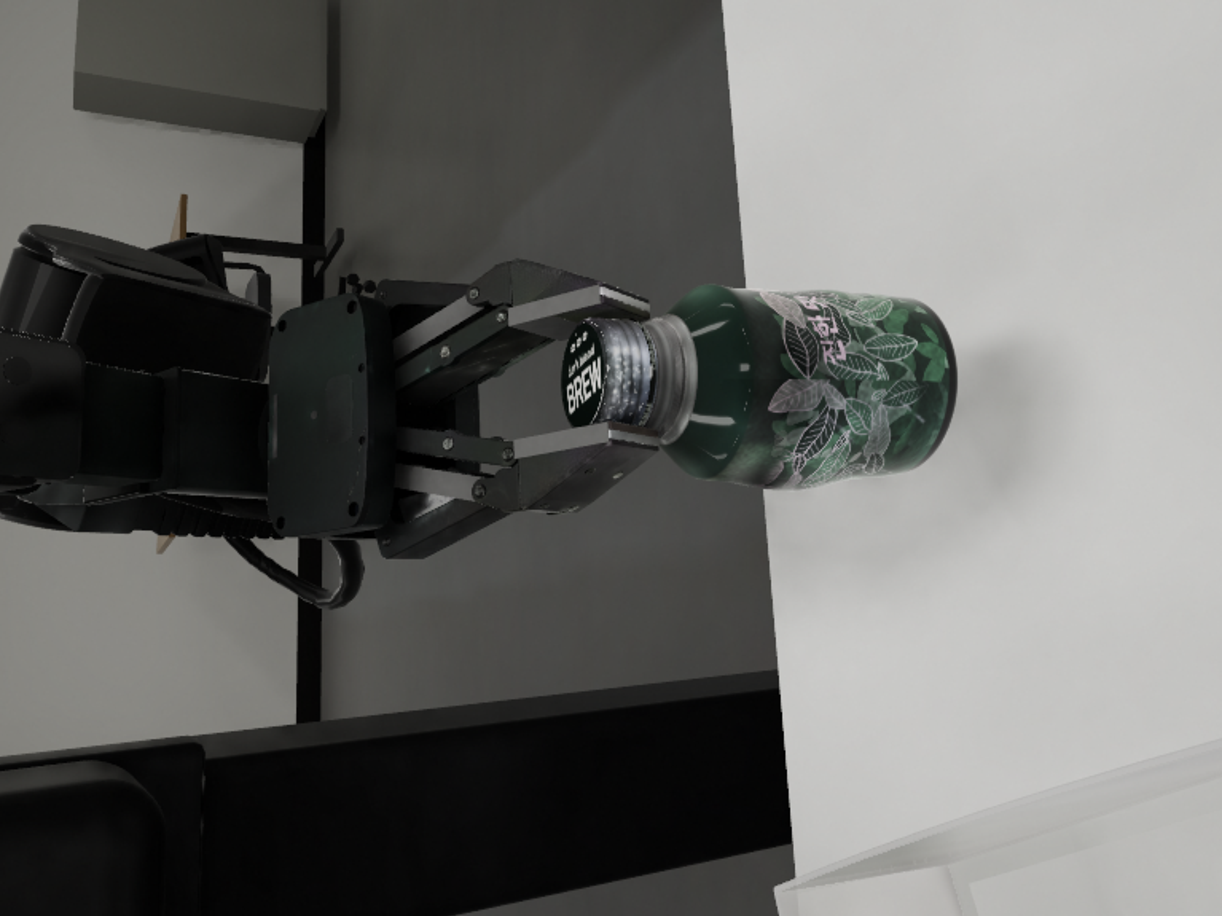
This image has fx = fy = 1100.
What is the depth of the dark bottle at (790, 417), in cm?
37.8
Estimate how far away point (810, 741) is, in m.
0.564
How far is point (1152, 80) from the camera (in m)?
0.402
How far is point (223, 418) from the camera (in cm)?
38.3
